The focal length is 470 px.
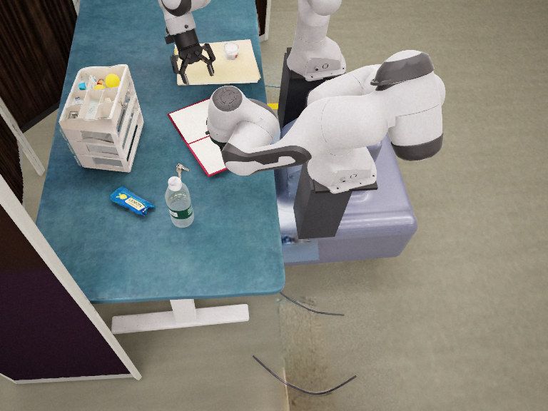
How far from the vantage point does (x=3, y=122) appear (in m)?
1.95

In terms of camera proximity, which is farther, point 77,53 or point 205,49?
point 77,53

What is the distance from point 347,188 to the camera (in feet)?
4.88

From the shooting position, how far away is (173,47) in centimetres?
179.1

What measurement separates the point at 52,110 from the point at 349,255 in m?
1.50

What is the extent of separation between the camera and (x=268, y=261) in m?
1.35

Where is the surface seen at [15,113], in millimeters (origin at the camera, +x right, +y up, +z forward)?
(-1106, 392, 2023)

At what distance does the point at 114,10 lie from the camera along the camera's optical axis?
1.88 metres

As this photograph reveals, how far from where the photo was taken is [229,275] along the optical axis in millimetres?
1314

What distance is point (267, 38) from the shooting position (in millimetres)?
2975

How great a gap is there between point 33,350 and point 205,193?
0.72 meters

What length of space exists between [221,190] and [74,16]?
1152 mm

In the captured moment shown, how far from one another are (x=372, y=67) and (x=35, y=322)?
1.11 metres

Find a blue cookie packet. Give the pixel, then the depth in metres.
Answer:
[135, 207], 1.374 metres

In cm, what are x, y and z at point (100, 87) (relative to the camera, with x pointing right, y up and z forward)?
(-49.6, 33.9, 135.6)

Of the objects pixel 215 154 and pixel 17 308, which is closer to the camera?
pixel 17 308

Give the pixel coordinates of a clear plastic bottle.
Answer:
(178, 210)

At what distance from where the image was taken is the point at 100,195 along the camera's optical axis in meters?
1.42

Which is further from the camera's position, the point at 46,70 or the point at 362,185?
the point at 46,70
